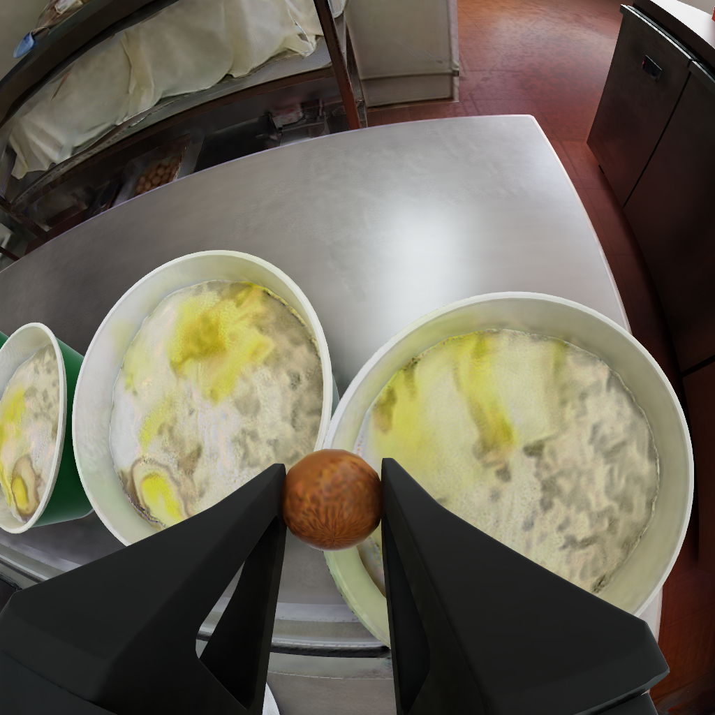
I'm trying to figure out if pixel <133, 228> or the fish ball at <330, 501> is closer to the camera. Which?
the fish ball at <330, 501>
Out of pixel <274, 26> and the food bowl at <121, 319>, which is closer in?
the food bowl at <121, 319>
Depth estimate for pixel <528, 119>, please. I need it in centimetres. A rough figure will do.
about 26 centimeters
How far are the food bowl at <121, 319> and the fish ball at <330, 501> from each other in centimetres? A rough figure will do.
about 19 centimeters
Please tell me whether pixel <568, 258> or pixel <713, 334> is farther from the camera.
pixel <713, 334>
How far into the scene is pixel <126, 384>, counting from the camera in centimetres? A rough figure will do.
about 19 centimeters
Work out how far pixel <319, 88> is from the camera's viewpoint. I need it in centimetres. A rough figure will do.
about 123 centimeters
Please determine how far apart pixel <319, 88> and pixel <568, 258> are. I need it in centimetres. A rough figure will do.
about 150 centimeters
